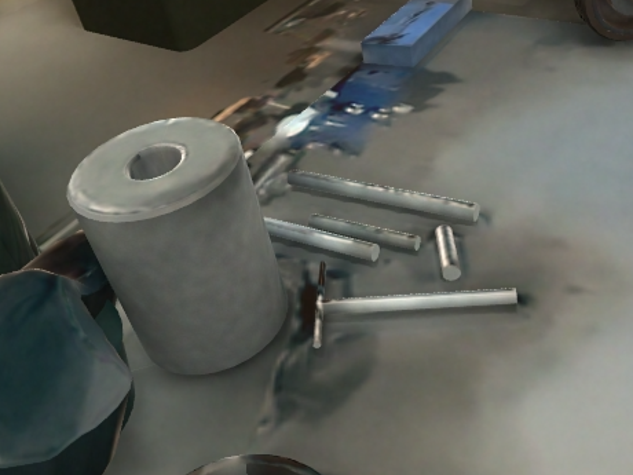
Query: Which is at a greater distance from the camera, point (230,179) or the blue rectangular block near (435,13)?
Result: the blue rectangular block near (435,13)
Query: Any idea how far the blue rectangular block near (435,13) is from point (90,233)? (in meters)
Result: 0.793 metres
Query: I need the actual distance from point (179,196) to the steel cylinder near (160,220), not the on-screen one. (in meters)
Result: 0.028 metres
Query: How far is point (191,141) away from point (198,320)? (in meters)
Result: 0.177 metres
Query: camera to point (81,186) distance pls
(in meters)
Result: 0.699 metres
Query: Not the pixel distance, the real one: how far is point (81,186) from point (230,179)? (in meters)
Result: 0.144 metres
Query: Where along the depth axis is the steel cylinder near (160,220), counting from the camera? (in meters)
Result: 0.647 metres
